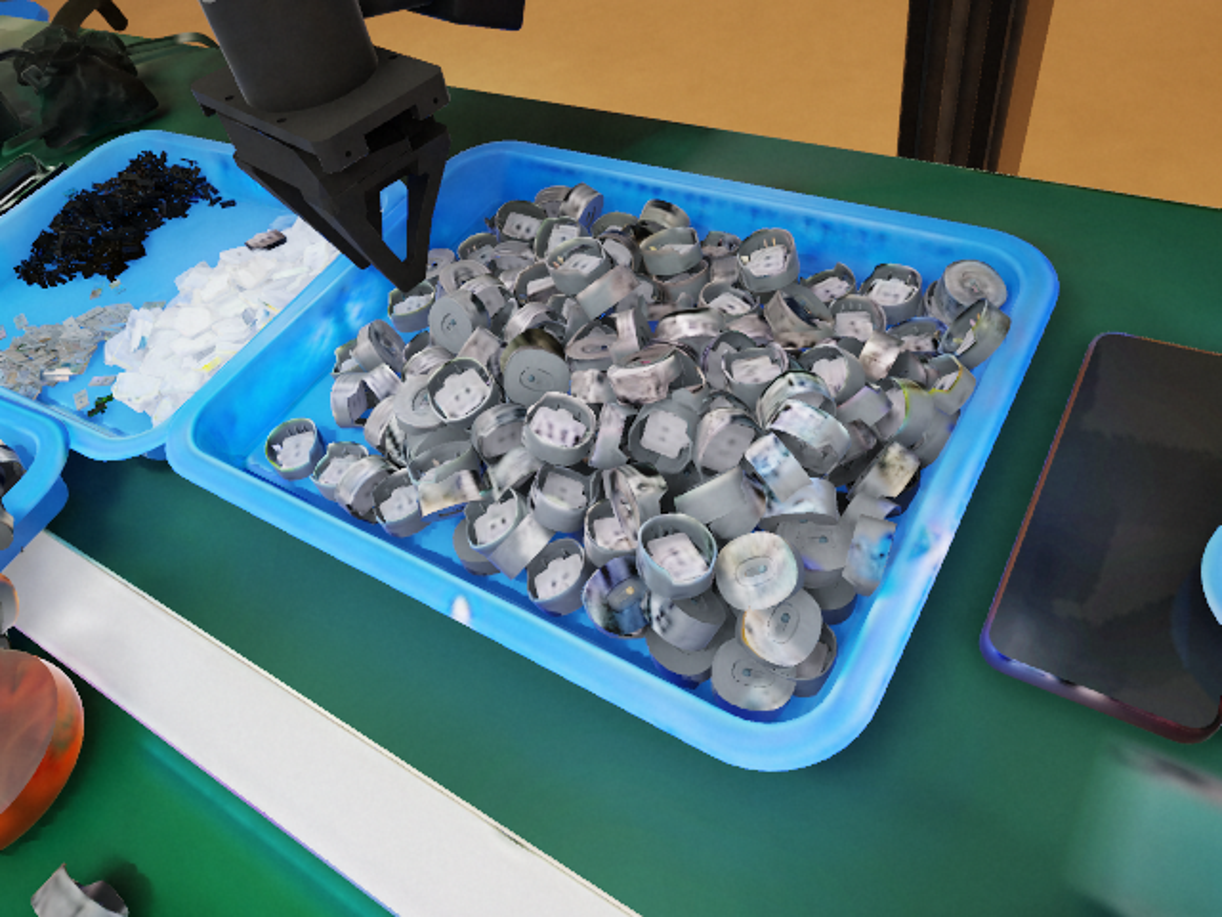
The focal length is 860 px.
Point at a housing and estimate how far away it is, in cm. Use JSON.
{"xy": [688, 570], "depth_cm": 28.6}
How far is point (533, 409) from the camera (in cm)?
34.1
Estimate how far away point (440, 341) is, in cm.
40.6
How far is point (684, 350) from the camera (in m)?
0.335
